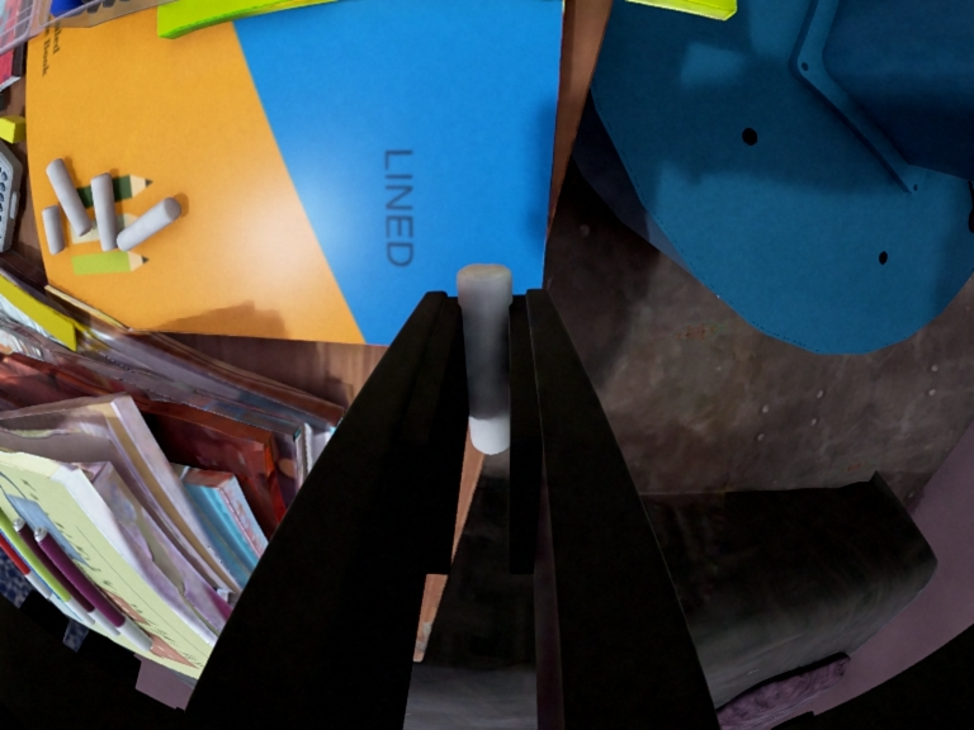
1. Can you see if the yellow strip packet at [24, 306] is left of the fingertips? Return a boolean.
true
2. Tell me how the hand must move, in its own frame, to be at the white stick at [76, 217].
left: 17.0 centimeters; up: 3.6 centimeters; forward: 4.8 centimeters
3. If I'm looking through this camera, how far away is the yellow strip packet at [24, 306]?
12.1 centimeters
